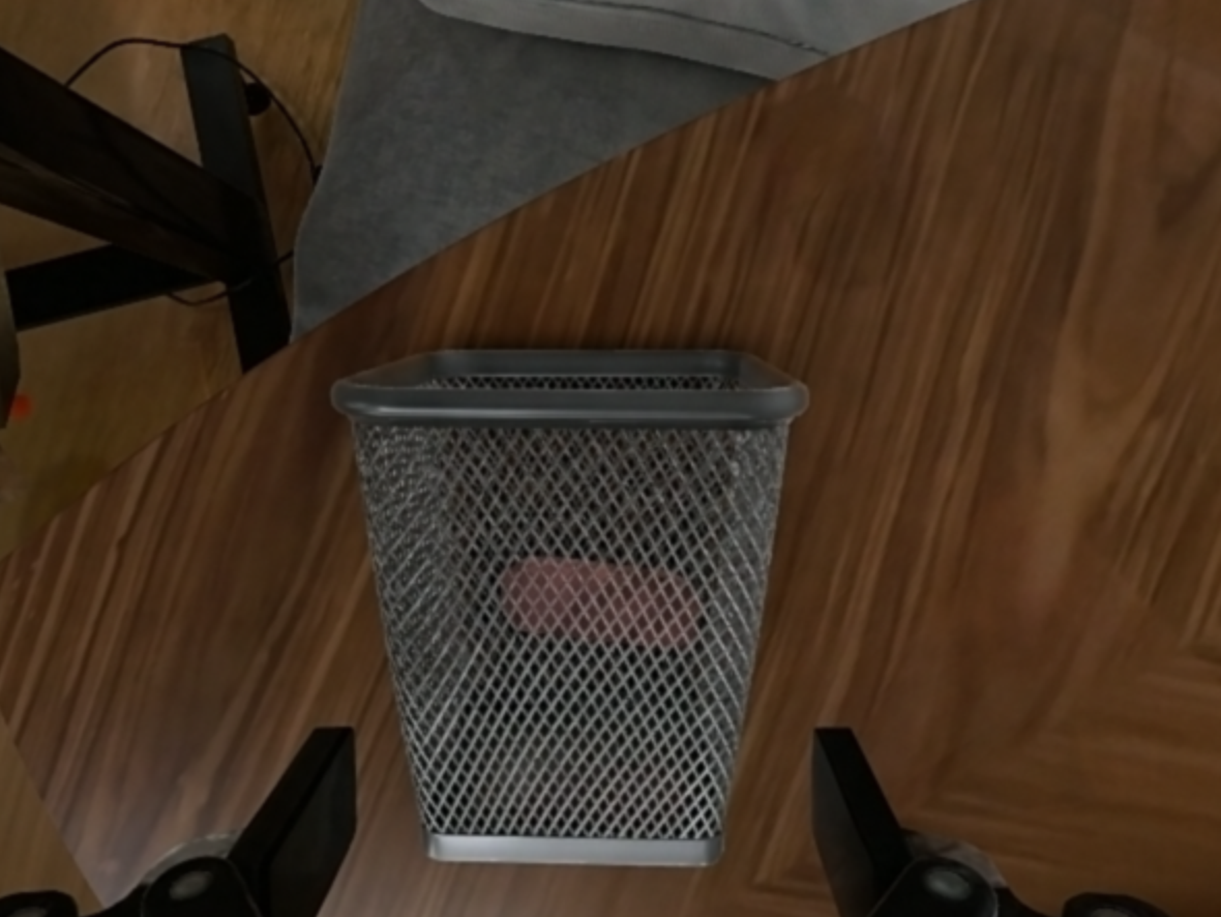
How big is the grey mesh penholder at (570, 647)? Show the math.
Real size ≈ 13.3 cm
Edges: (570, 350), (570, 863)
Apparent size = 863 - 350 = 513 px
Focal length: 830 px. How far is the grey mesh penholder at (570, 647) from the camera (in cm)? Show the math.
Depth = focal length * real size / apparent size = 830 * 13.3 / 513 = 21.5 cm
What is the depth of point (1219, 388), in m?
0.25
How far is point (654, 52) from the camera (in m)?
0.76
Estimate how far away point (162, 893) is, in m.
0.11
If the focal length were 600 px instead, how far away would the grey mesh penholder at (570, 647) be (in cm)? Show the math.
Depth = focal length * real size / apparent size = 600 * 13.3 / 513 = 15.6 cm
